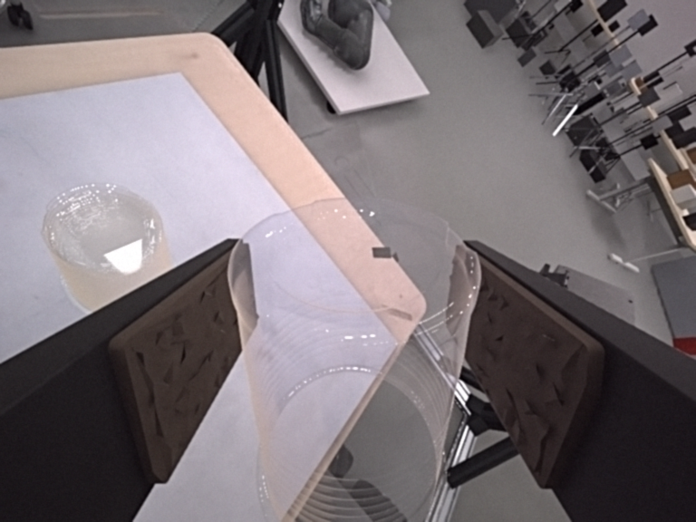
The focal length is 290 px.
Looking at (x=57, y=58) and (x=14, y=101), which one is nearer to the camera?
(x=14, y=101)

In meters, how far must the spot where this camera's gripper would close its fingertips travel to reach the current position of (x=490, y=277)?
0.036

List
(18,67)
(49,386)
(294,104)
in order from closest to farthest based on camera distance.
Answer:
(49,386)
(18,67)
(294,104)

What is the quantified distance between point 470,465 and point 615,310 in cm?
106.7

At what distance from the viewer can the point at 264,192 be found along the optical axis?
40.9 cm

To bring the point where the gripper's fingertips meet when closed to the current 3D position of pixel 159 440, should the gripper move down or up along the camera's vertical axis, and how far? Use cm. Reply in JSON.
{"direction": "down", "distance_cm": 1.8}

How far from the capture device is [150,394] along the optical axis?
0.127 feet

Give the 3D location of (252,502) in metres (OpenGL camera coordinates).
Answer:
(-0.096, -0.241, -0.288)

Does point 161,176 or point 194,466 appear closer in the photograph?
point 194,466

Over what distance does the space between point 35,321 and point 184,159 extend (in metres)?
0.223

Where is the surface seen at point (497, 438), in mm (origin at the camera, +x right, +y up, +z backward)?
(726, -858, -1396)

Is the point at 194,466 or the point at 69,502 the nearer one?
the point at 69,502

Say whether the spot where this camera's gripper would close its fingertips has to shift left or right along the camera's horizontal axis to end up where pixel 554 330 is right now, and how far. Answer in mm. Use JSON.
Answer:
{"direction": "right", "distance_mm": 27}

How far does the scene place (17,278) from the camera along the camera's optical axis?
251mm

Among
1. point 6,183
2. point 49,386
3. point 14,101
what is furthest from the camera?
point 14,101

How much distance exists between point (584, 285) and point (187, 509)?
0.489 metres

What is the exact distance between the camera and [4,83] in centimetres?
30.5

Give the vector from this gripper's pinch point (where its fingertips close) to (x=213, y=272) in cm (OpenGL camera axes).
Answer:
(-2.7, 0.5, 2.4)

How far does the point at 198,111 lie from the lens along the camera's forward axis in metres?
0.395

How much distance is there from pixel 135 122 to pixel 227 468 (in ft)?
1.316

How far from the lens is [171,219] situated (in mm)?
333

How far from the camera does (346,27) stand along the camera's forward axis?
5.062ft

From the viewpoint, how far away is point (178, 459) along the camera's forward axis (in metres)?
0.045

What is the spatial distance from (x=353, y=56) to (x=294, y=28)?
0.312 m

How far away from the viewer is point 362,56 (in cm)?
141.7

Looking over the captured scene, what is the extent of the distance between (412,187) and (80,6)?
154.0 cm

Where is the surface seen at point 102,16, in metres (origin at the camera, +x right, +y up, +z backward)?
(-0.873, 0.870, -1.027)
